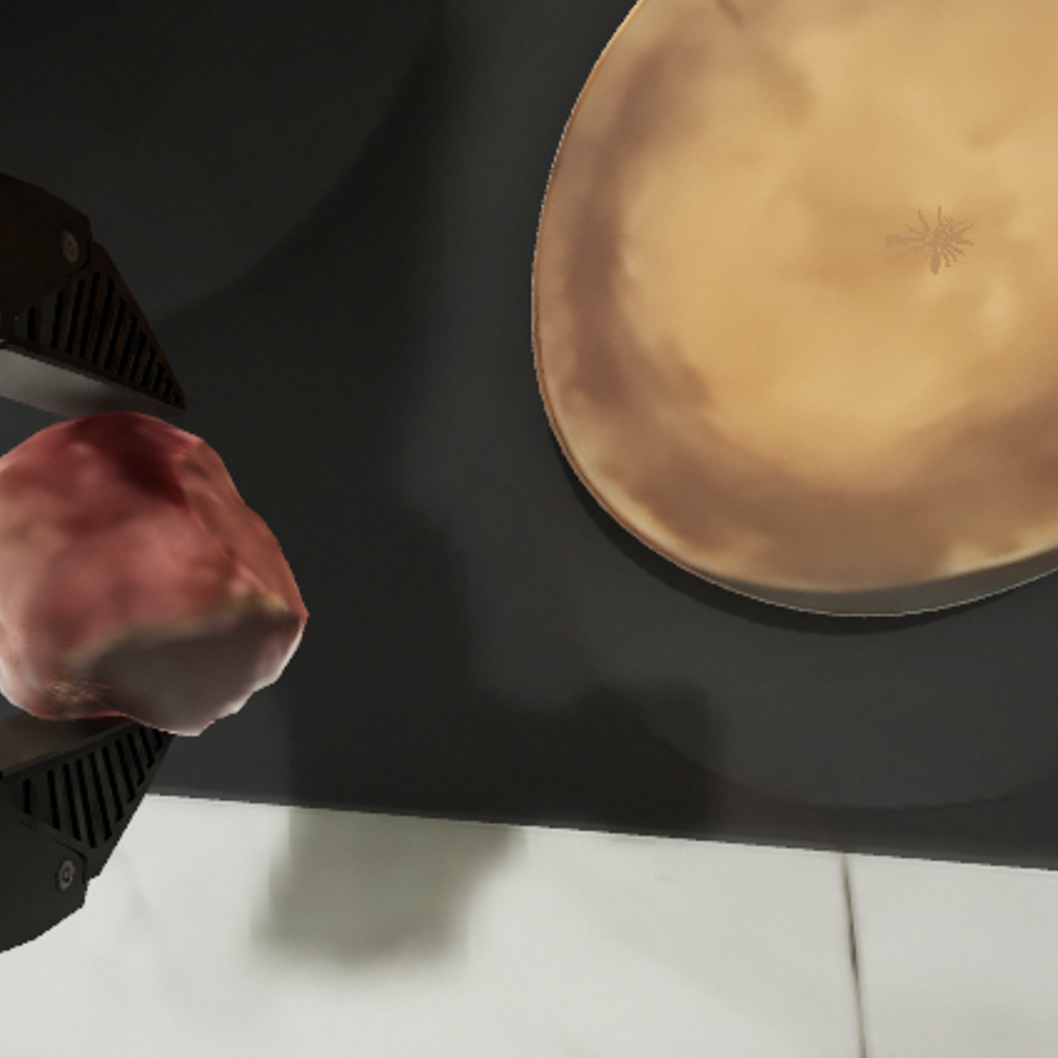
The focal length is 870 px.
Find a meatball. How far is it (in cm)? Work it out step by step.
Location: (138, 522)
Edge pixels: (19, 444), (211, 723)
Apparent size = √((211 − 19)² + (723 − 444)²) = 339 px
Physical size ≈ 6.5 cm
Depth = focal length × physical size / apparent size = 870 × 6.5 / 339 = 16.7 cm
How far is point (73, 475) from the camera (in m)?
0.162
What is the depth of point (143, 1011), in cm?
35.7
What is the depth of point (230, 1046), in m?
0.335
